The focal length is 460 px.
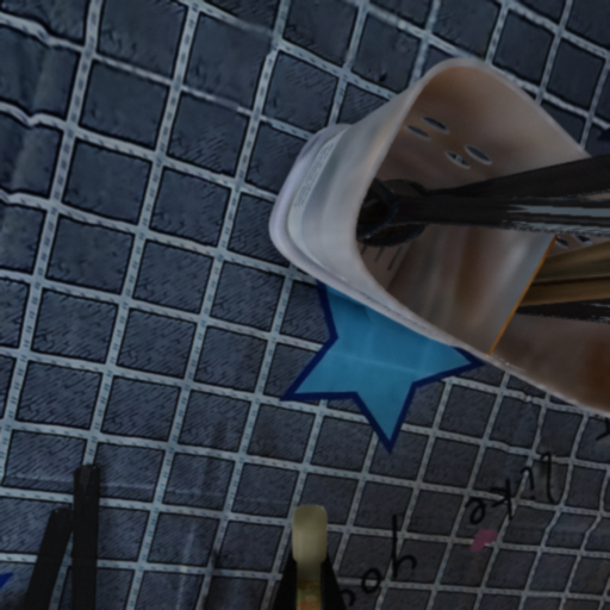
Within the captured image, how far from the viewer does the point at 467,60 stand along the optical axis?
0.145m

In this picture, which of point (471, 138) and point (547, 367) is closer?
point (471, 138)

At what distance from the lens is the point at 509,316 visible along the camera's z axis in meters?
0.178

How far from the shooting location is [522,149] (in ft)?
0.607

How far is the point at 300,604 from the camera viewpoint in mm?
114

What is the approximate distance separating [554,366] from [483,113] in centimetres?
14.0

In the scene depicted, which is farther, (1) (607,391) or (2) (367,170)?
(1) (607,391)

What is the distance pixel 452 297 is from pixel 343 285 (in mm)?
70

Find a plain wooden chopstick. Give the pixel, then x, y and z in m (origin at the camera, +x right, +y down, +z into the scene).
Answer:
(551, 292), at (0.113, -0.006, 0.212)

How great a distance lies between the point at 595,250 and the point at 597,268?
0.013 m

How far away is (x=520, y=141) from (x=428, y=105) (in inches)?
1.51

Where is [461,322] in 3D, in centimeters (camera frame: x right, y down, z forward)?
(6.8, 0.8, 20.1)

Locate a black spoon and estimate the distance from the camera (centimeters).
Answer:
(533,209), 17.8 centimeters

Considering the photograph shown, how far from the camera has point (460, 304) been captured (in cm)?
20.7

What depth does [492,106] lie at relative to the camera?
6.59 inches

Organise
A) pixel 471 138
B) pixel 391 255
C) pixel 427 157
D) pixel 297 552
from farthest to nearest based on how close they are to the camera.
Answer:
1. pixel 391 255
2. pixel 427 157
3. pixel 471 138
4. pixel 297 552

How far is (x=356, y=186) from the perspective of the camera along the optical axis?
15.1 cm

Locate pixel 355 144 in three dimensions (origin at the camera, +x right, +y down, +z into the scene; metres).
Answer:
(0.020, -0.063, 0.180)

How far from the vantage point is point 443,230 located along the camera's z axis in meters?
0.249
